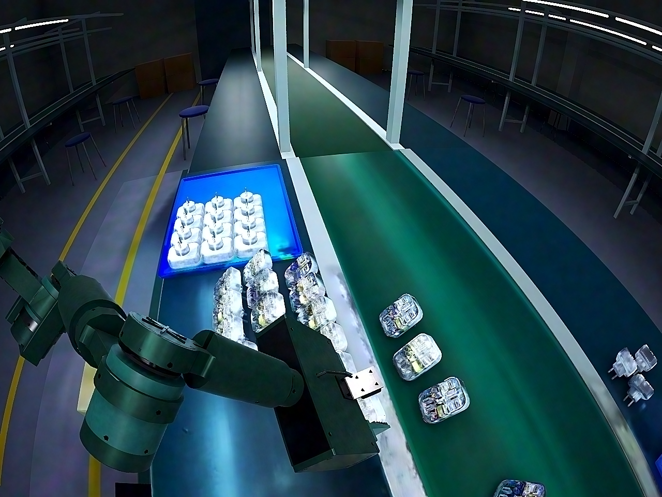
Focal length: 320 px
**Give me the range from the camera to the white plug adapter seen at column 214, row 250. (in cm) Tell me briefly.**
Depth: 73.2 centimeters.

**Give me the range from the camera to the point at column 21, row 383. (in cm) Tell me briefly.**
Depth: 105.9 centimeters.

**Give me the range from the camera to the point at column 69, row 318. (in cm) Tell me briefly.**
Depth: 20.4 centimeters.

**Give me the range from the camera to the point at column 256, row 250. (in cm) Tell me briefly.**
Depth: 75.1 centimeters.

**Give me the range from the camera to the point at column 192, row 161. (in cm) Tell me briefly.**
Depth: 118.7 centimeters.

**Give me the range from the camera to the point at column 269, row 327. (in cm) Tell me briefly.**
Depth: 31.9 centimeters.

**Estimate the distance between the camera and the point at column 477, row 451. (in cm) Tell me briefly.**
The point at column 477, row 451 sits about 42.2 centimeters away.

